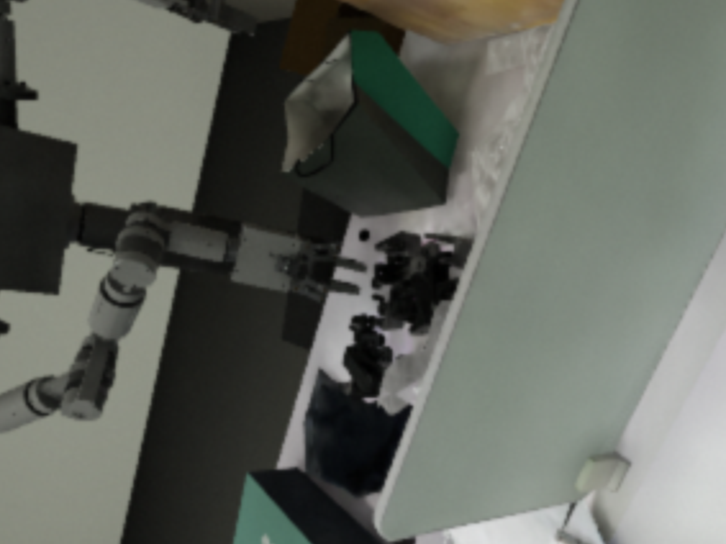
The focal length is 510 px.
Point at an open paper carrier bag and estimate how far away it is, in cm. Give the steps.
Location: (378, 175)
Opposite edges: (304, 79), (436, 205)
Span in pixels = sqrt((436 - 304)**2 + (205 - 79)**2) = 182 px
True span ~ 27.2 cm
Distance from the camera = focal length * true span / span in pixels = 510 * 27.2 / 182 = 76.2 cm
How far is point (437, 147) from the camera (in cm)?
74.9
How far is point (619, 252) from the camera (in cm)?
39.4
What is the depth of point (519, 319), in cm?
36.5
